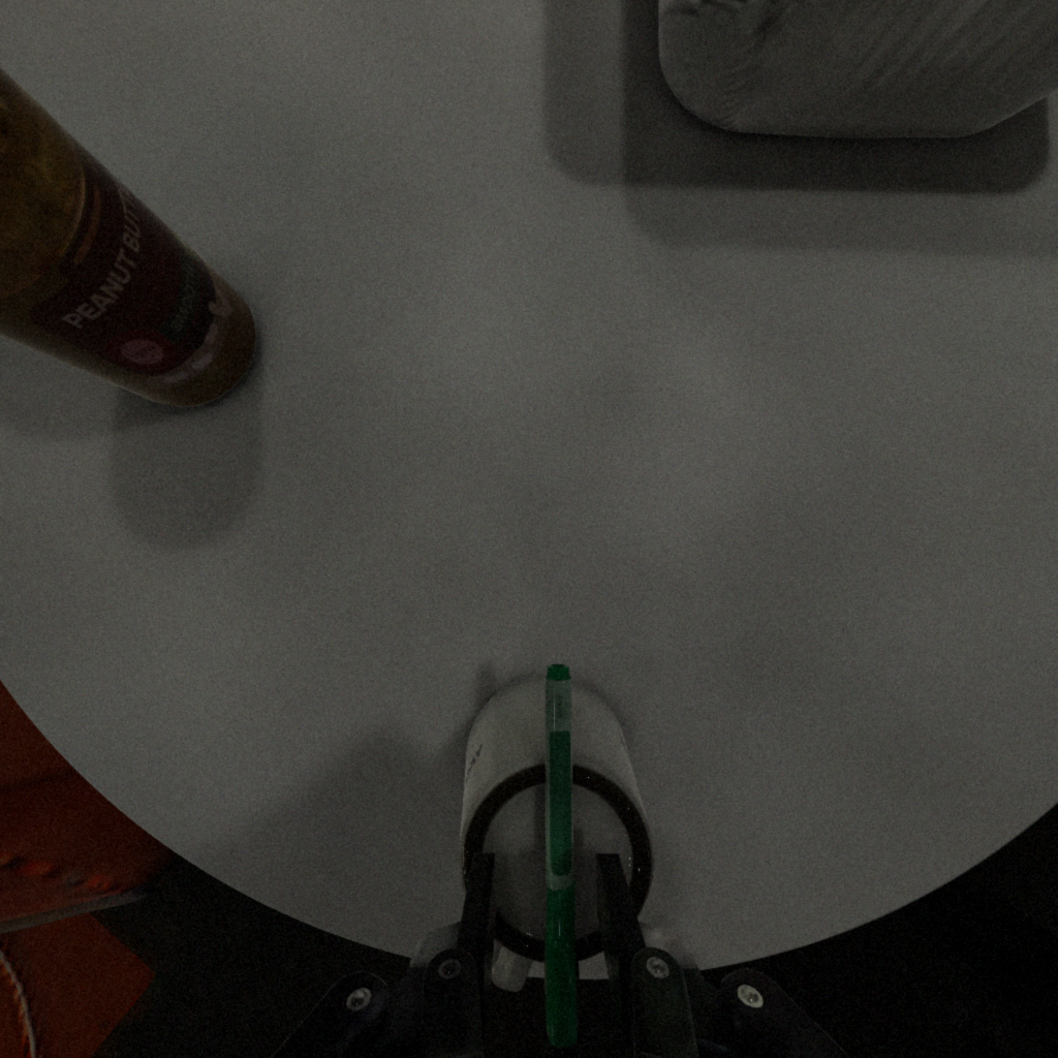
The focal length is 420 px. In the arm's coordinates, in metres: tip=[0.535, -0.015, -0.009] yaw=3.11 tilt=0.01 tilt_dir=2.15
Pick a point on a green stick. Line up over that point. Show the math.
Green stick: pixel (554, 853)
Going straight down, the gripper lands at: (543, 840)
Gap right in the picture ≈ 0.003 m
Gap up in the picture ≈ 0.004 m
Picture right, in the arm's axes = (cos(yaw), sin(yaw)) = (cos(3.11), sin(3.11)) = (-1.000, 0.032)
Picture up, in the arm's axes = (-sin(yaw), cos(yaw)) = (-0.032, -1.000)
Move = gap right × picture right + gap up × picture up = 0.003 × (-1.000, 0.032) + 0.004 × (-0.032, -1.000) = (-0.003, -0.004) m
Target = tip + move = (0.535, -0.015) + (-0.003, -0.004) = (0.532, -0.019) m
Distance to move = √((-0.003)² + (-0.004)²) = 0.005 m
Lined up already (within 0.02 m)? 0.005 < 0.02, so yes
